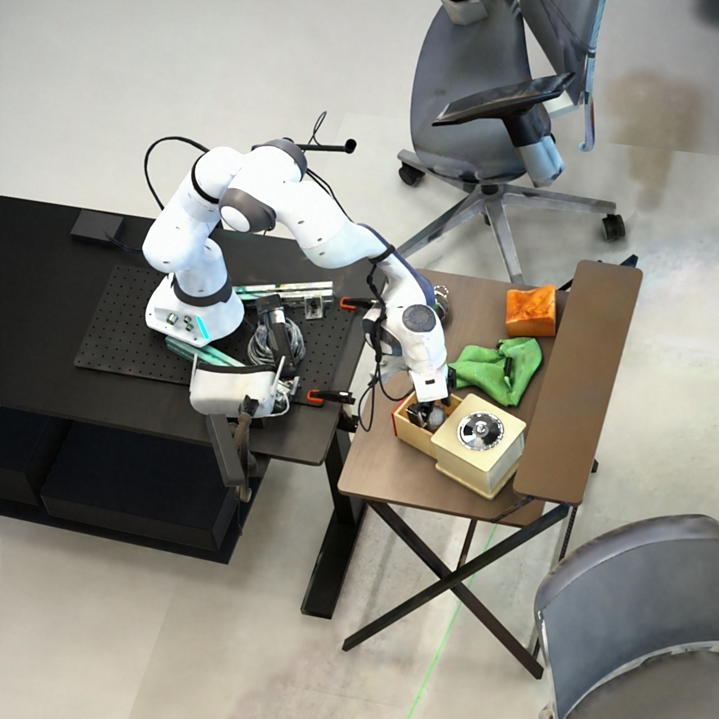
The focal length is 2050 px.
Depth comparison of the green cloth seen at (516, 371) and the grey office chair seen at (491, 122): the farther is the grey office chair.
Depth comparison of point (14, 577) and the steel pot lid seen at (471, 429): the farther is point (14, 577).
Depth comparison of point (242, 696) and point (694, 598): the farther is point (242, 696).
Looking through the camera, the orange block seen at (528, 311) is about 457 cm away.
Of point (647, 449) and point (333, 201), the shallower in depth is point (333, 201).
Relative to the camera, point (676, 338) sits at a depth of 543 cm.
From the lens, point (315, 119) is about 605 cm away.
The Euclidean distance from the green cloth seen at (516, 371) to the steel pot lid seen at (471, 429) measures 26 cm.
